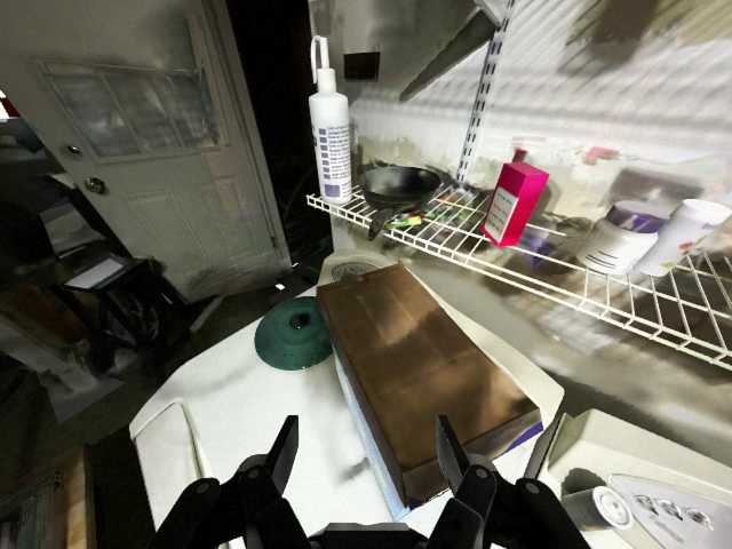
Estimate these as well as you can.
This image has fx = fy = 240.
Prompt: Check: the spot at pixel (432, 312) nearer than 43 cm to camera? Answer yes or no.
Response: yes

Prompt: Next, the distance between the spot at pixel (132, 469) and the black frying pan at (407, 182). Report lengths in cm.
Response: 182.7

Prompt: What's the camera depth reading for the white tub at (619, 243) in cm?
Response: 36.1

